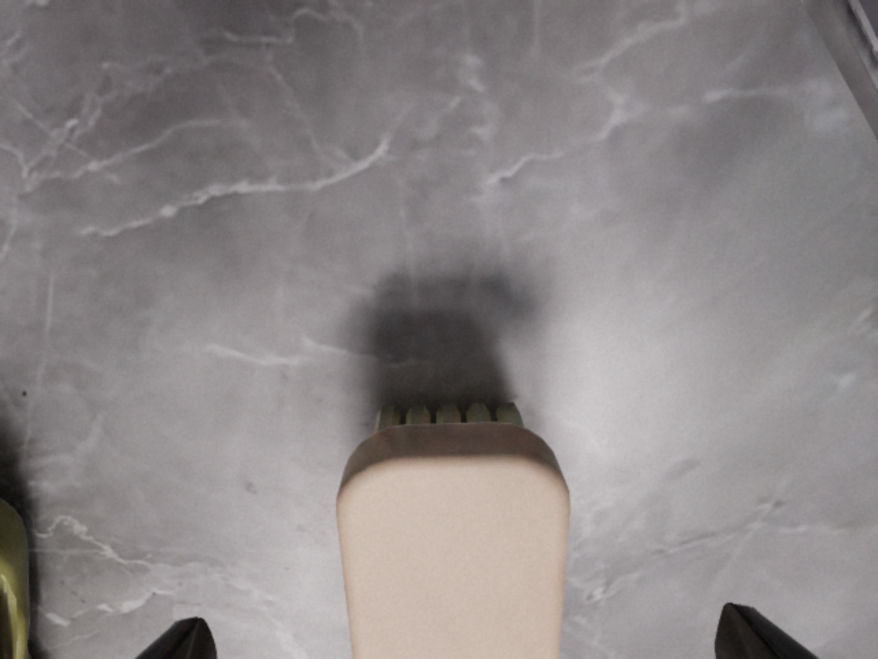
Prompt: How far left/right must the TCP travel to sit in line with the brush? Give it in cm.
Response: Right: 0.2 cm

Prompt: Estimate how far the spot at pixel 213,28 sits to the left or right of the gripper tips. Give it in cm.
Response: Left: 5.8 cm

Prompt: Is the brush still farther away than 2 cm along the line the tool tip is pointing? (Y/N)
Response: Y

